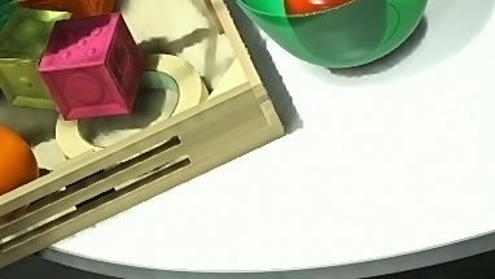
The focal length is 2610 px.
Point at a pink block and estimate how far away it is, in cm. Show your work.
Location: (93, 57)
Endpoints: (84, 16), (98, 116)
Size in the image = sqrt((98 - 84)^2 + (116 - 16)^2) = 101 px
Actual size ≈ 7.2 cm
Distance from the camera = focal length * actual size / size in the image = 2610 * 7.2 / 101 = 186.1 cm
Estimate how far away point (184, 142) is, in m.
1.814
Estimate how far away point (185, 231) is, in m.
1.797
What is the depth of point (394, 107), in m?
1.821
